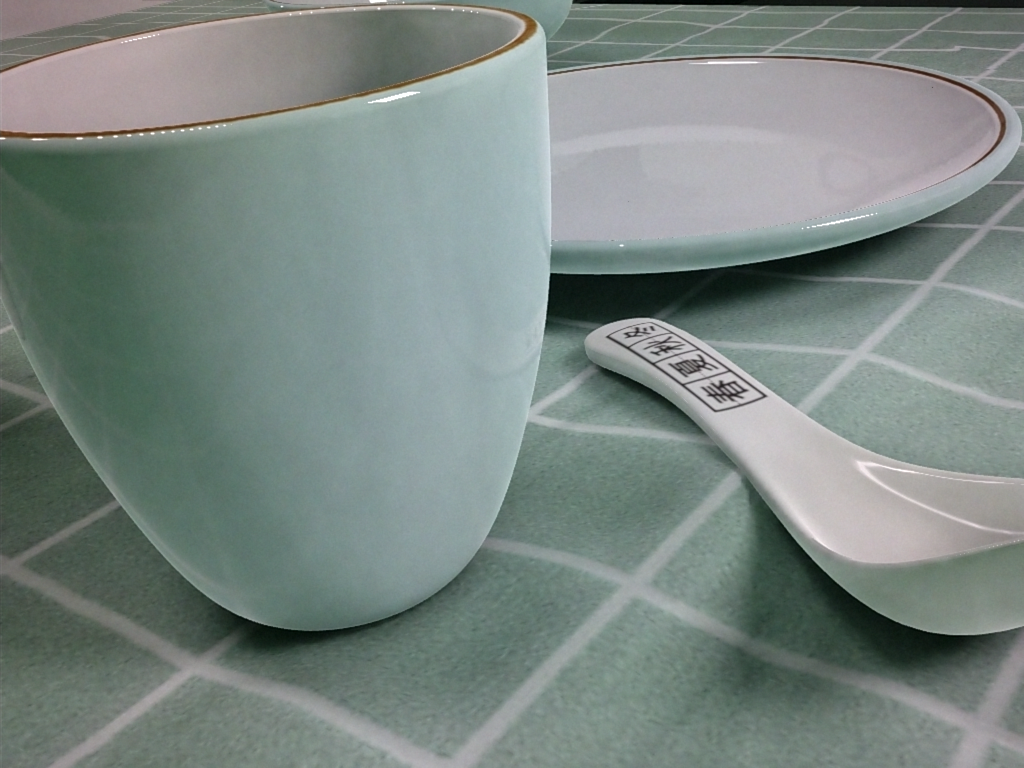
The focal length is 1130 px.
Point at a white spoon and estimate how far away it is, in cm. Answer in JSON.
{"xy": [909, 526], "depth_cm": 15.8}
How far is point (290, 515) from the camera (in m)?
0.131
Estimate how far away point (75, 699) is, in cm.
15.0
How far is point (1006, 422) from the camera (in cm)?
18.5
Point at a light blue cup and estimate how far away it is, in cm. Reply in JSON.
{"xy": [376, 260], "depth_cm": 11.6}
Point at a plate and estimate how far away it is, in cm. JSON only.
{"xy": [833, 119], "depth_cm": 33.2}
